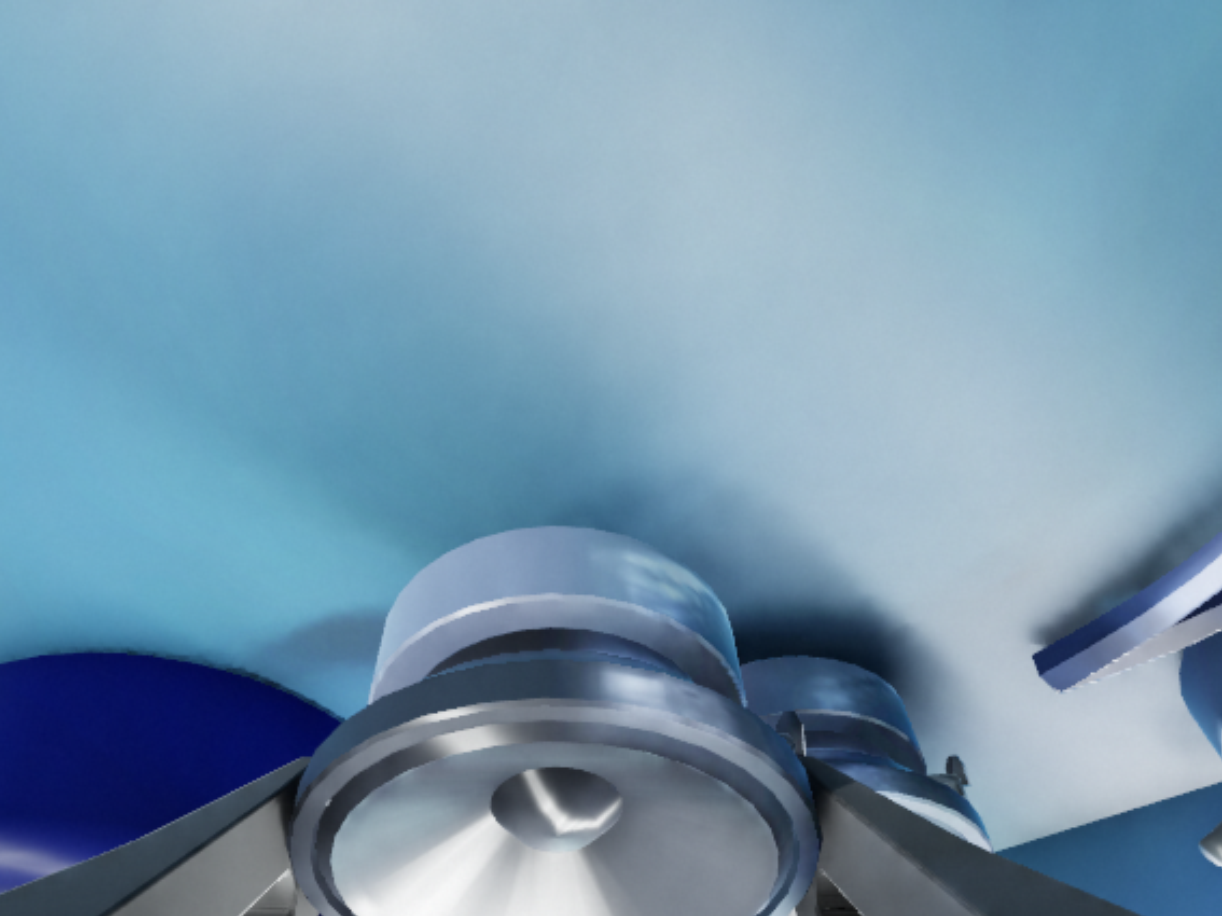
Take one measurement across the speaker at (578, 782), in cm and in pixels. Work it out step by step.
Real size: about 5.7 cm
Edge pixels: (374, 674), (799, 900)
Apparent size = sqrt((799 - 374)^2 + (900 - 674)^2) = 481 px
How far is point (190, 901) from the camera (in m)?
0.08
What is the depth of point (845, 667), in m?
0.16
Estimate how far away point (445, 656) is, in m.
0.11
